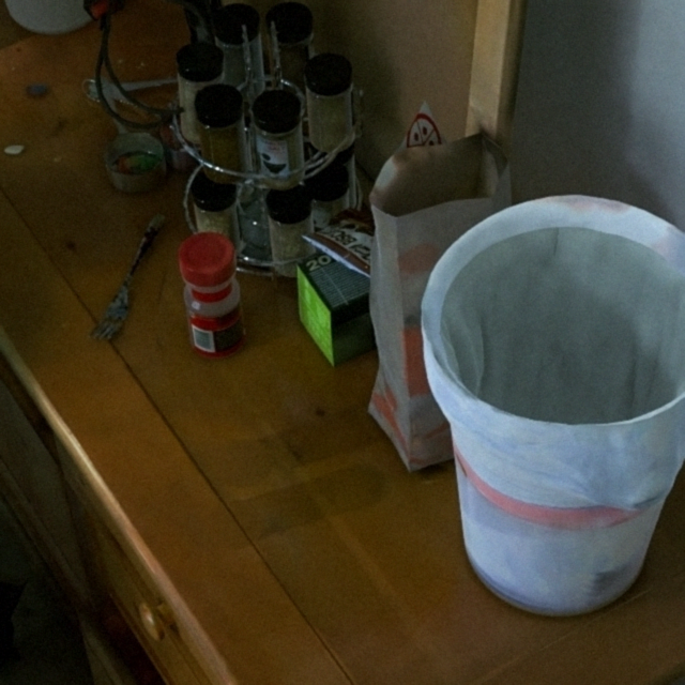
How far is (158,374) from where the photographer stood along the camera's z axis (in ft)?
6.392

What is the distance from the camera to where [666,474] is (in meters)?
1.527

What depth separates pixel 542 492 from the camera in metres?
1.579

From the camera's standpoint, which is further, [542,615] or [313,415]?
[313,415]

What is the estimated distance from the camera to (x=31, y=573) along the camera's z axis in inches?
112.58

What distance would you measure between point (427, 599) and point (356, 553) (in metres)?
0.079

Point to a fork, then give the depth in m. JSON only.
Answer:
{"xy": [112, 317], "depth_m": 1.991}

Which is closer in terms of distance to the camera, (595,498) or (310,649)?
(595,498)

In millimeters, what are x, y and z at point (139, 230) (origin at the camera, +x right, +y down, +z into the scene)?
(-206, -114, 2063)

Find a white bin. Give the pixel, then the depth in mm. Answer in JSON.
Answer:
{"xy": [590, 469], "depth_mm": 1519}

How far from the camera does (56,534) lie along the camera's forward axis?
2.613 m

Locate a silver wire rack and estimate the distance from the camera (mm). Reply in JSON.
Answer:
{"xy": [255, 217], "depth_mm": 2055}

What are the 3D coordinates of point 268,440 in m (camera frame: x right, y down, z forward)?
(-0.069, 0.091, 1.895)

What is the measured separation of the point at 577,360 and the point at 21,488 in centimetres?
115.1

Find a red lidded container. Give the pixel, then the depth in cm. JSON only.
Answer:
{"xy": [221, 325], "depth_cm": 191.6}

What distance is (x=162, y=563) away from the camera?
1815 mm

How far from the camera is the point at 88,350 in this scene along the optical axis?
1969mm

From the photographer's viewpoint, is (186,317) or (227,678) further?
(186,317)

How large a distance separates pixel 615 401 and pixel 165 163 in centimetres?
59.4

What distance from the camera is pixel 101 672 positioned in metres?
2.414

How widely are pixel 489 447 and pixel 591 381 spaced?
0.250m
